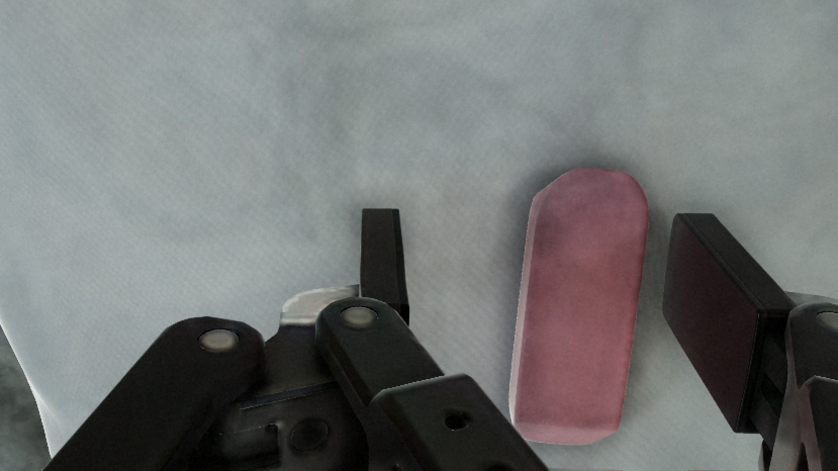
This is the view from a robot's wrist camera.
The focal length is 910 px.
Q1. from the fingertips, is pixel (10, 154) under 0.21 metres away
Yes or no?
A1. Yes.

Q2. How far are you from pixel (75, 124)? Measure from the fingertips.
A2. 9.0 centimetres.

